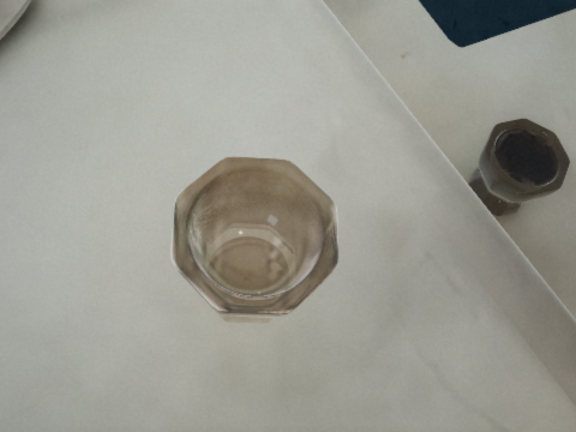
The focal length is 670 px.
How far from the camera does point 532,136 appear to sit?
27.8cm

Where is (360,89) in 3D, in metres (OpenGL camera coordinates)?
(0.021, 0.036, -0.192)

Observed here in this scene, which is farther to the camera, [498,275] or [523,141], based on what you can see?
[523,141]

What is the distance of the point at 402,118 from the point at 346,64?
0.90 inches

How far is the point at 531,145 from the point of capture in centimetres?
27.5

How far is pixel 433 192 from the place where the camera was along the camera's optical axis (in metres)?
0.182

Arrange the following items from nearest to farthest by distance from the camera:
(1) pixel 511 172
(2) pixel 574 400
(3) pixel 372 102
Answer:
(2) pixel 574 400
(3) pixel 372 102
(1) pixel 511 172

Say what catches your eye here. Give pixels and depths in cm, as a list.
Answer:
- small dark cup [517,145]: 27.4 cm
- small brown glass [265,262]: 15.5 cm
- sink basin [436,178]: 18.4 cm

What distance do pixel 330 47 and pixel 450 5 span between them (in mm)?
65

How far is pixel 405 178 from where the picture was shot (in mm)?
183

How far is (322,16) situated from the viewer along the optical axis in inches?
7.88

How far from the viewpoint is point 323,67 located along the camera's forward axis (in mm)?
193

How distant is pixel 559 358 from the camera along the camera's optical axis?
16.8 centimetres

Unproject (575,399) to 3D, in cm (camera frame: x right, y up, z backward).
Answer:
(7.0, -4.5, -16.5)

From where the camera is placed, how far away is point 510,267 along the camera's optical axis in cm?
17.7

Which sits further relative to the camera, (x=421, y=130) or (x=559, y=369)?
(x=421, y=130)

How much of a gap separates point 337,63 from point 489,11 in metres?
0.067
